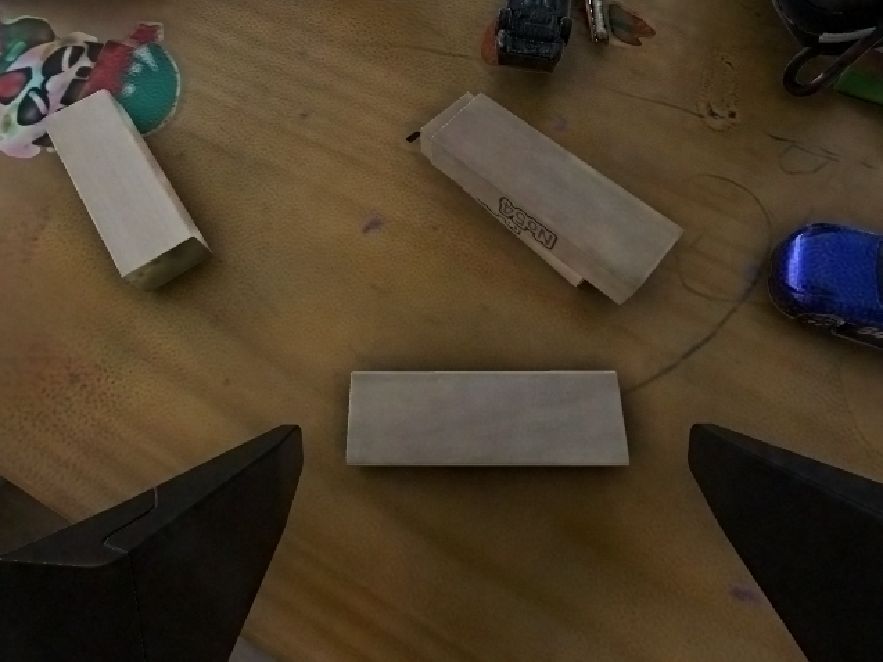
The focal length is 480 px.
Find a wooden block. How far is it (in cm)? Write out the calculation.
Position in the image: (380, 407)
Endpoints: (347, 418), (623, 418)
Size in the image = 623 - 347 = 276 px
True size ~ 7.5 cm
Distance from the camera = focal length * true size / size in the image = 480 * 7.5 / 276 = 13.0 cm
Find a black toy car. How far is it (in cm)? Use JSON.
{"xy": [542, 28], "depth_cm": 17.4}
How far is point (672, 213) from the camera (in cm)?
16.9
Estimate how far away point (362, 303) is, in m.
0.158
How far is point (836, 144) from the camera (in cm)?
17.8
